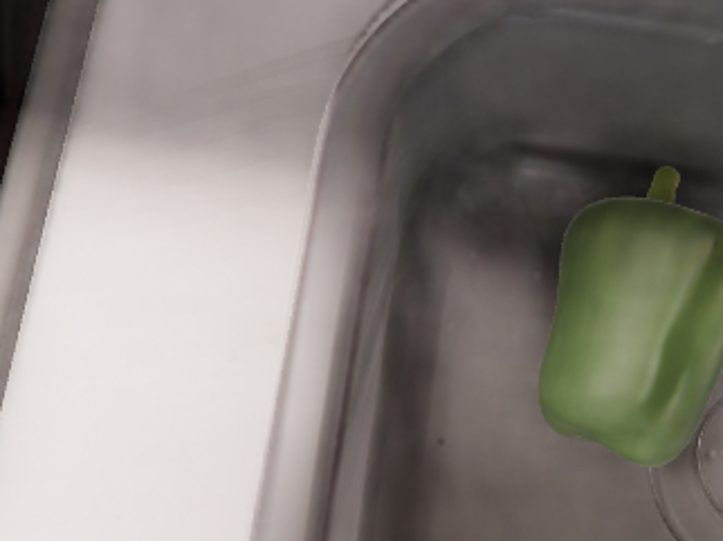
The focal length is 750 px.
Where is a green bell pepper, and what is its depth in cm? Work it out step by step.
Location: (685, 274)
Endpoints: (577, 439), (690, 209)
Size in pixels = sqrt((690 - 577)^2 + (439 - 209)^2) = 256 px
Real size: about 5.5 cm
Distance from the camera = focal length * real size / size in pixels = 750 * 5.5 / 256 = 16.1 cm
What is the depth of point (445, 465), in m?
0.19
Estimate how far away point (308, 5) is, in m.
0.15
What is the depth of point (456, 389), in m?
0.20
